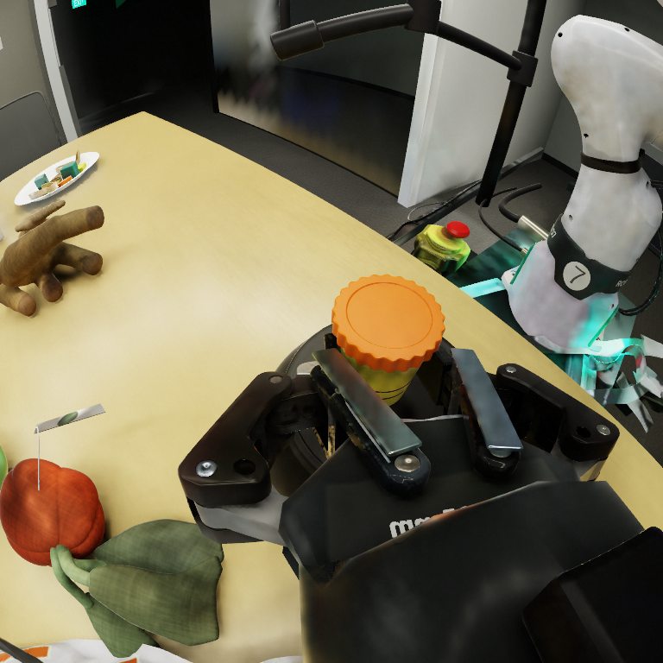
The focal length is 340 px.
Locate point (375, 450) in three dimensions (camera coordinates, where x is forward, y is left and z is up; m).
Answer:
(0.078, -0.011, -0.029)

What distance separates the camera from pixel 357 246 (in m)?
0.372

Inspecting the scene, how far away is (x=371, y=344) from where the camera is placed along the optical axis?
0.130m

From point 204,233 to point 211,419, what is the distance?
9.57 inches

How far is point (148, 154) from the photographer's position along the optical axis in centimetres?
55.7

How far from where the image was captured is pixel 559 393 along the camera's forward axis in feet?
0.345

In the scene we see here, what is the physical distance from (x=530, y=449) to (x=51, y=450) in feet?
1.087

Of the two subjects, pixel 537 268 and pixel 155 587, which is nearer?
pixel 155 587

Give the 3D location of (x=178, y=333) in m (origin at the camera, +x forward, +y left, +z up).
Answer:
(0.288, 0.141, -0.002)

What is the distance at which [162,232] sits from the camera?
383 mm

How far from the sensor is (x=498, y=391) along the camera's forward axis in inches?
4.78

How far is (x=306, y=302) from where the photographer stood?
0.316m

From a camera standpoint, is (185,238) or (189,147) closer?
(185,238)

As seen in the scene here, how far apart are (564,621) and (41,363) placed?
1.312ft

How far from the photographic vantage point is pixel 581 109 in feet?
0.695

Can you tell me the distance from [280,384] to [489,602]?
9.5 cm
